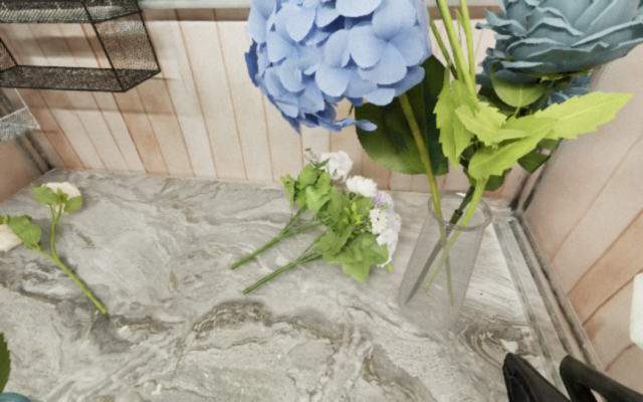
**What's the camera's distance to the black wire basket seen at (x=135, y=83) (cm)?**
Roughly 52.5 cm.

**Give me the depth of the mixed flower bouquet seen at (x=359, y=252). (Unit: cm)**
50.5 cm, roughly.

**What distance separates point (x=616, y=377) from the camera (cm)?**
Point (x=616, y=377) sits about 41.8 cm away.

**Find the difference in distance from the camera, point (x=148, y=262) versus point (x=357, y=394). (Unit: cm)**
Just about 17.2 cm.

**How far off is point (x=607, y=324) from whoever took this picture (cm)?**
I'd say 44.2 cm.

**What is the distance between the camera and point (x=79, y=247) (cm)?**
The camera is 58.5 cm from point (x=79, y=247).

